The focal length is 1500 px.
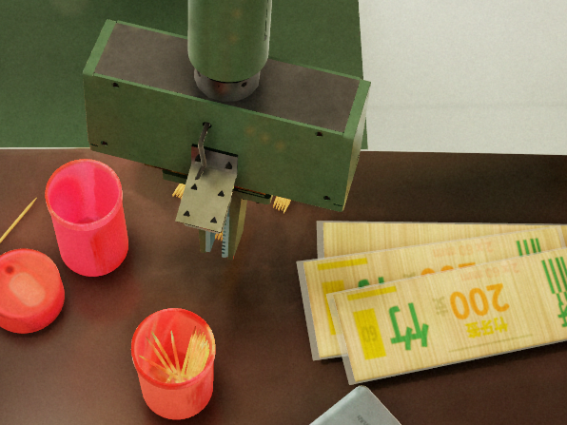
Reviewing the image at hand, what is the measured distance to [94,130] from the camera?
2.837 feet

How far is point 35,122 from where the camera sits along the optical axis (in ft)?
5.38

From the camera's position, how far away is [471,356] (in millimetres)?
961

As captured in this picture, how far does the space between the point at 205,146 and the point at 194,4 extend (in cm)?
11.0

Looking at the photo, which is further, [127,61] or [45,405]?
[45,405]

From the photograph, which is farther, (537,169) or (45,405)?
(537,169)

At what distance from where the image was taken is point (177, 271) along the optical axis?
1.00m

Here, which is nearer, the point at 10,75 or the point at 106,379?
the point at 106,379

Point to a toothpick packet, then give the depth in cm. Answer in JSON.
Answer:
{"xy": [415, 313], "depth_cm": 97.2}

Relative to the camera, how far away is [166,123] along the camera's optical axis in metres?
0.84

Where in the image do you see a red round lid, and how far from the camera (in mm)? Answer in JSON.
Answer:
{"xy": [21, 304], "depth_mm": 961}

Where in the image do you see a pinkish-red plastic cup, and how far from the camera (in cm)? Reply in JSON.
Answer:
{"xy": [92, 195], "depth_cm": 98.8}

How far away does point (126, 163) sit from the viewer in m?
1.04

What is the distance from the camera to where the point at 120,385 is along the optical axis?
37.87 inches

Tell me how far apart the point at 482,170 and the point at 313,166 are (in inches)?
9.31

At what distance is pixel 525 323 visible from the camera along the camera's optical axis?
97.0 centimetres

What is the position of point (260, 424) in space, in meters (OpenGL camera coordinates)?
(-0.015, -0.135, -0.952)

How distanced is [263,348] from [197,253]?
0.267 feet

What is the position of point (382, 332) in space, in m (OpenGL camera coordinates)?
(0.064, -0.077, -0.965)

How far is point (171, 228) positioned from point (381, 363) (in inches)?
6.80
